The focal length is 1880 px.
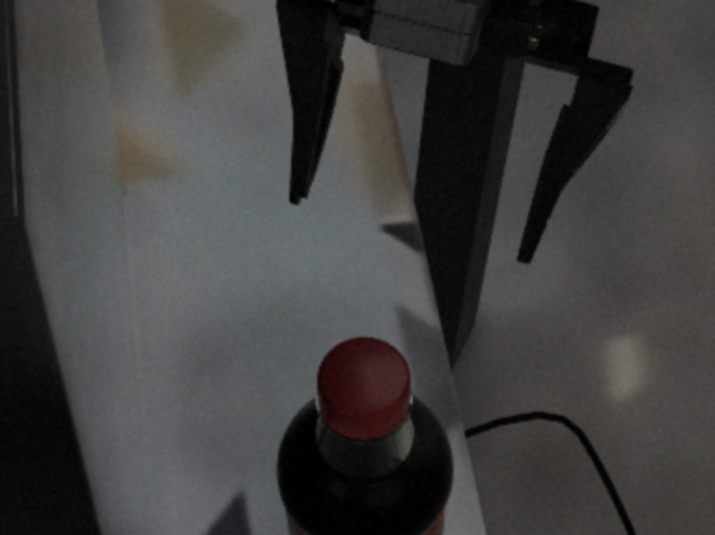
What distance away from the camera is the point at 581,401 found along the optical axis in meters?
1.739

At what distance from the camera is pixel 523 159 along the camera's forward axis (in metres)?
1.867

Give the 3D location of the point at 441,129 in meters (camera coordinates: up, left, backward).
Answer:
(0.104, -0.064, -1.418)

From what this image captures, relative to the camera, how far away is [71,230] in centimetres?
49.0

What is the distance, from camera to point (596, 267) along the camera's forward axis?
1.809 meters

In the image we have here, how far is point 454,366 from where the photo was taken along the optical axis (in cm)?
175.2

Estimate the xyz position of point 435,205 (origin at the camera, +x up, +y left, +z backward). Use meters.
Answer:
(0.049, -0.063, -1.514)

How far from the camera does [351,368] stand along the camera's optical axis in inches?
24.25

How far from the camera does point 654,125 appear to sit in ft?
6.207

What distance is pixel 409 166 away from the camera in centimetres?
185.8

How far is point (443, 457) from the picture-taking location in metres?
0.666
